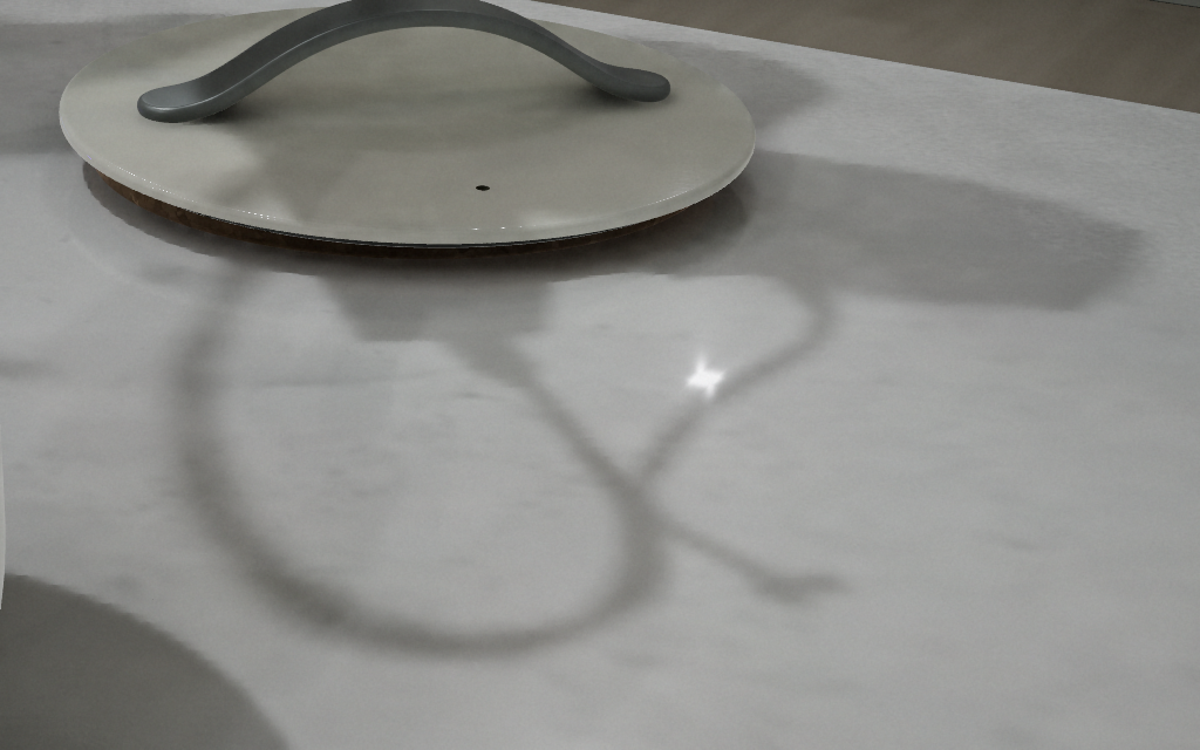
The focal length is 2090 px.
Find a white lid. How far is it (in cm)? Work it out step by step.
Position in the image: (556, 121)
Endpoints: (60, 123), (753, 123)
Apparent size = 753 - 60 = 693 px
True size ≈ 19.9 cm
Distance from the camera = focal length × true size / apparent size = 2090 × 19.9 / 693 = 60.0 cm
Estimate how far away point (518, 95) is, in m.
0.63
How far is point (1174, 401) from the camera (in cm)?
48.8
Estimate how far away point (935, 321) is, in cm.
52.6
